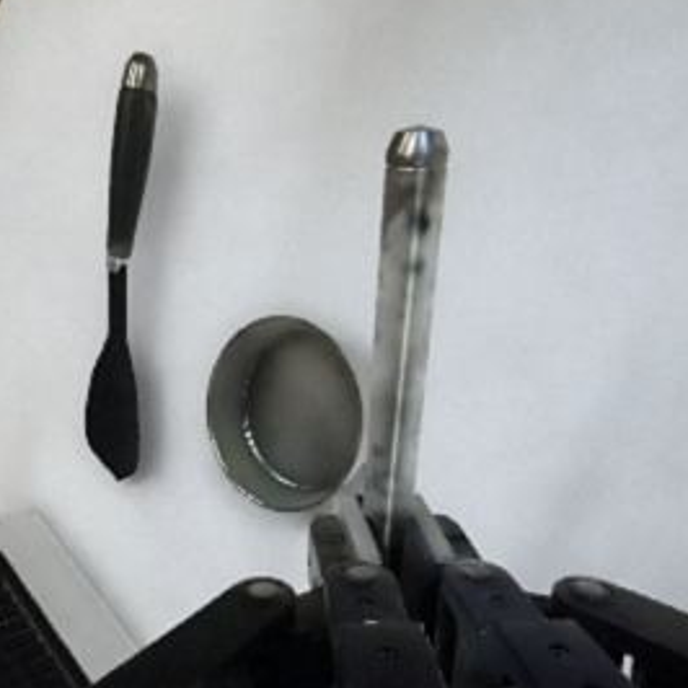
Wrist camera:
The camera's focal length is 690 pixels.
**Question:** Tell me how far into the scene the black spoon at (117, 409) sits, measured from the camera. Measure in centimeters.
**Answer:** 40.6

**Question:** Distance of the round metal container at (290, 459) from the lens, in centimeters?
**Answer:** 35.1

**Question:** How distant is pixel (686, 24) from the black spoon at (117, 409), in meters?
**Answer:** 0.318

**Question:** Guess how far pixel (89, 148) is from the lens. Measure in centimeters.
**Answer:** 44.3

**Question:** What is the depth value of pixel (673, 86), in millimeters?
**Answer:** 271

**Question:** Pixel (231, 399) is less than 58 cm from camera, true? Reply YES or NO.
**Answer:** YES

